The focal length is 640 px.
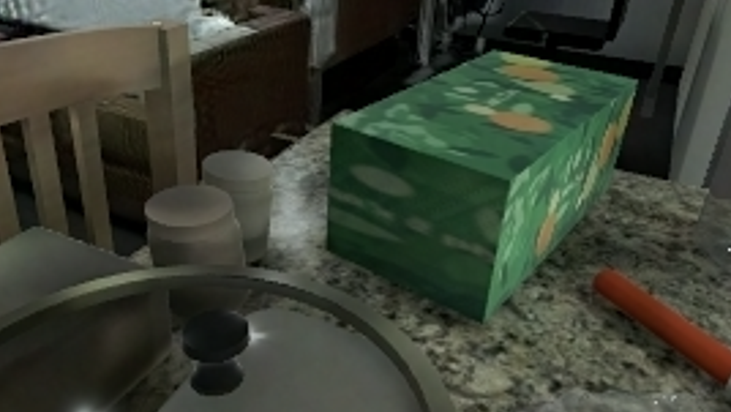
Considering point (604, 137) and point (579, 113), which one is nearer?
point (579, 113)

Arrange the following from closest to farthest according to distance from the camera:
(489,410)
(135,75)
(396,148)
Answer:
(489,410) < (396,148) < (135,75)

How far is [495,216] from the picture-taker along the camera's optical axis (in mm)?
346

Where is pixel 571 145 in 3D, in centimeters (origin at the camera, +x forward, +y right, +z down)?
(40.5, 12.4, -3.8)

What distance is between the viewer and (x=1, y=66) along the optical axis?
18.81 inches

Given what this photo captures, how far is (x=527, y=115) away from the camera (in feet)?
1.365

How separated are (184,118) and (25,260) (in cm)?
36.9

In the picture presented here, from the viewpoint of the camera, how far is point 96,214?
2.027 feet

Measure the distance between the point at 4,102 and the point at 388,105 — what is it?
0.315 meters

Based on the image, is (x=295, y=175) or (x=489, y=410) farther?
(x=295, y=175)

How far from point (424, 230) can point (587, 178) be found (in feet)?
0.515

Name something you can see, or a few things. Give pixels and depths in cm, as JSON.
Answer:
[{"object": "green box", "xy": [486, 175], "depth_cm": 34.0}]

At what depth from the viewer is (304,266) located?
0.417 m

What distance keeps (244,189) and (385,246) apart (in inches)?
3.69

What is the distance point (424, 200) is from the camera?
36.9cm

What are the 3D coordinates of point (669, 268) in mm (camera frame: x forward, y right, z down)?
(449, 198, 40)

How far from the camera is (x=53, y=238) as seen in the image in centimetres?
32.2

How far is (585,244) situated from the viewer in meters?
0.468
